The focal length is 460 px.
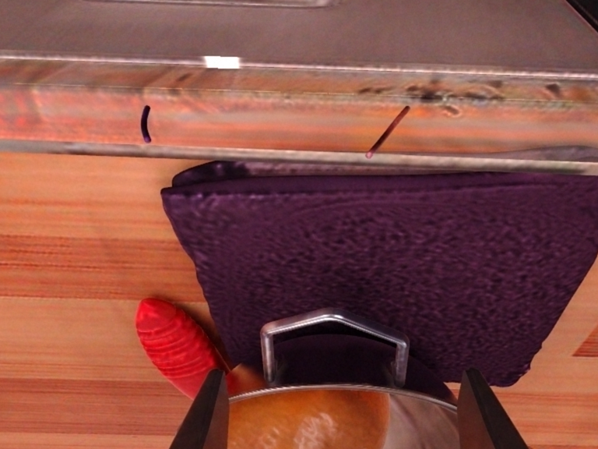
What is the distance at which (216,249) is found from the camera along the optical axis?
121 mm

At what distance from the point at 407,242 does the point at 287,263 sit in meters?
0.032

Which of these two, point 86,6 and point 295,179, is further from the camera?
point 86,6

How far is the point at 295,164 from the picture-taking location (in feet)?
0.364

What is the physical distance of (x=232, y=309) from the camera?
147mm

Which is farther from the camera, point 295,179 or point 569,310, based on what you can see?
point 569,310

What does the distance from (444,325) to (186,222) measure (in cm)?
8.9

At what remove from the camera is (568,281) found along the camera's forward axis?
0.130m

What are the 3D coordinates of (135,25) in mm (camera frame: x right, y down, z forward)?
(-65, -79, 188)

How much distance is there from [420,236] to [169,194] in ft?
0.203

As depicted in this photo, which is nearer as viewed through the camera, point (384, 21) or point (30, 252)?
point (30, 252)

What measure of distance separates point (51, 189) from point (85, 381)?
0.115m

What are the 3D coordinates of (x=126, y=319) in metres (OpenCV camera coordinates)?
(-0.063, 0.035, 0.173)

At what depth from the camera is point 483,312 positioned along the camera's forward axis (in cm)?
14.3

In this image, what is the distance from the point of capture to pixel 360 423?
0.135m

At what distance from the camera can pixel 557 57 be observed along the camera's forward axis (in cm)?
17.3

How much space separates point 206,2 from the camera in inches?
8.15
